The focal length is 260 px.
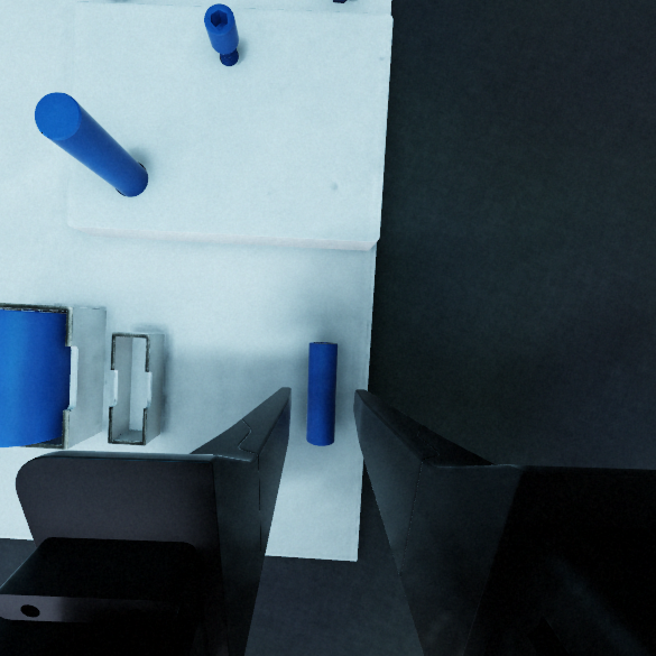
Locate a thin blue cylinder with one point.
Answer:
[325, 365]

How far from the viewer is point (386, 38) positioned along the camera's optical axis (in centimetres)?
12.7

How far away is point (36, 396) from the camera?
95 millimetres

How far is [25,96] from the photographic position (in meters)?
0.119

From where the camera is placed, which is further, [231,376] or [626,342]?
[626,342]

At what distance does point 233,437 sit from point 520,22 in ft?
0.805

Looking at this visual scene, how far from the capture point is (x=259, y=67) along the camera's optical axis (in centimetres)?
12.0

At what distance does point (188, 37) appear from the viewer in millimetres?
116

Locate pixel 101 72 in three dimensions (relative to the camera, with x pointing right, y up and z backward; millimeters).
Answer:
(-109, 120, -111)

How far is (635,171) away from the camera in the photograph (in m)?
0.163

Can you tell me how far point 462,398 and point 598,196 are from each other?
5.16 inches

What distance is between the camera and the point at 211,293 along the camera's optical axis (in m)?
0.130

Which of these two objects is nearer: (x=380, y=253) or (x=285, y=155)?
(x=285, y=155)

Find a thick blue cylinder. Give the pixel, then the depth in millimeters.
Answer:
(33, 410), 94 millimeters

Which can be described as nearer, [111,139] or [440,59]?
[111,139]

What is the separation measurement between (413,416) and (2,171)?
0.845ft

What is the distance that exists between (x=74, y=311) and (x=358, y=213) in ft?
0.457

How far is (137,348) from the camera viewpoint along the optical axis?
125 mm

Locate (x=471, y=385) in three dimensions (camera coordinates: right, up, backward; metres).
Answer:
(0.075, -0.033, -0.152)

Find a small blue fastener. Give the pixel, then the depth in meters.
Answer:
(220, 30), 0.104 meters

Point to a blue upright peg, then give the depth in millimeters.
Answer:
[107, 164], 93 millimeters
